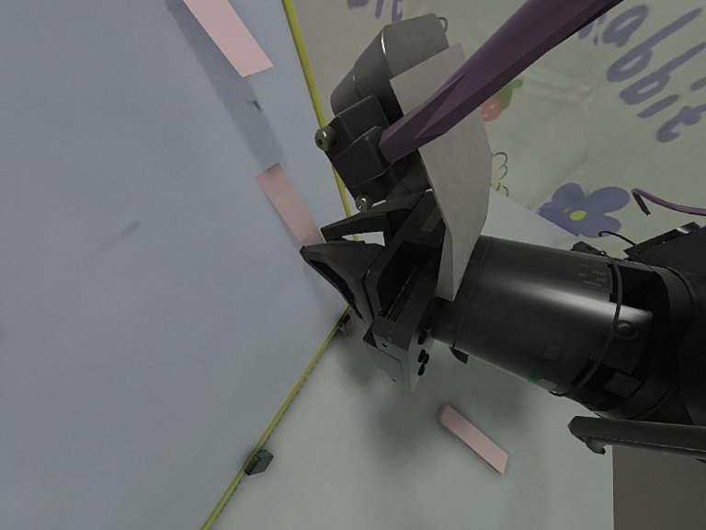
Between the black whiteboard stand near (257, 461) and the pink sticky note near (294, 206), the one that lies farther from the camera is the black whiteboard stand.
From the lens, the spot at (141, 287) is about 93 mm away.
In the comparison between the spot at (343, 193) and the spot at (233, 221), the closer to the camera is the spot at (233, 221).
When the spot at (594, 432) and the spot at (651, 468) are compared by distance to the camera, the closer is the spot at (594, 432).
